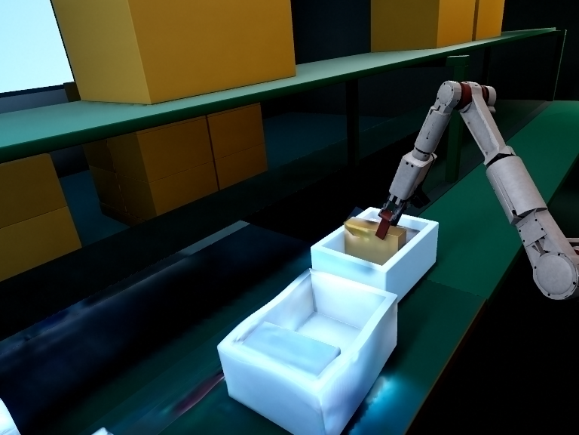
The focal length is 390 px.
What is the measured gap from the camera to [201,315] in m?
0.876

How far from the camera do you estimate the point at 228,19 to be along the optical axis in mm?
769

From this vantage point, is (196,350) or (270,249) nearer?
(196,350)

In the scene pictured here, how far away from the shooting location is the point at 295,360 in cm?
58.5

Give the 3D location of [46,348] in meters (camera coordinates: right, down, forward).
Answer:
(-0.510, 0.274, 0.821)

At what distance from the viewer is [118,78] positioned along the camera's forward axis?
726mm

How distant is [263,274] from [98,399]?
1.482 ft

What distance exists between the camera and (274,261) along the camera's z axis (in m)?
1.060

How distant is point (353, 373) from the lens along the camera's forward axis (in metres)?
0.584

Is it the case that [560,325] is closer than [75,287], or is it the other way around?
[75,287]

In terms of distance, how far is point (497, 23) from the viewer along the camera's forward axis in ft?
6.553

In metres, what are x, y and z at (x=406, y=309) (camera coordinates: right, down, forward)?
(0.249, 0.195, 0.831)

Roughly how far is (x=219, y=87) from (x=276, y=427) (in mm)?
625

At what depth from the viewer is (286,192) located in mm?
1526

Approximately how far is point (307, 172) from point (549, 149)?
1.075 meters

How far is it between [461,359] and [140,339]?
138.1 centimetres
